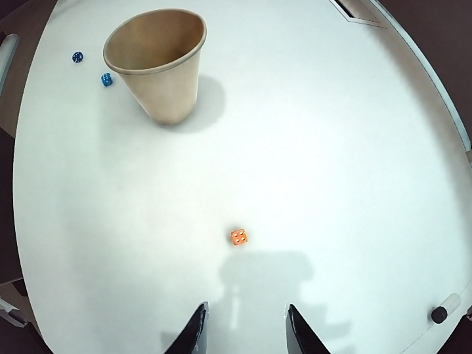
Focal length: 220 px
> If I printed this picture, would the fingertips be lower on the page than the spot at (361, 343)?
No
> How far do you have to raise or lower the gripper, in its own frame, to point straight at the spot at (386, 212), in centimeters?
Down 1.6 cm
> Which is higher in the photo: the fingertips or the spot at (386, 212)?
The spot at (386, 212)
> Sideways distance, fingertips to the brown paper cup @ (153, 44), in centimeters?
Left 8.4 cm
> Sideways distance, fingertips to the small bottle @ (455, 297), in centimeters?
Right 29.3 cm
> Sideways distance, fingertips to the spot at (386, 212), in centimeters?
Right 16.0 cm
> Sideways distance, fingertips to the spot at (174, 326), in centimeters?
Left 6.5 cm
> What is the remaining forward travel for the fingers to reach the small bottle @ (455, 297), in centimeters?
About 3.6 cm
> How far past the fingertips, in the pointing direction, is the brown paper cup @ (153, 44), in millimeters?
About 129 mm
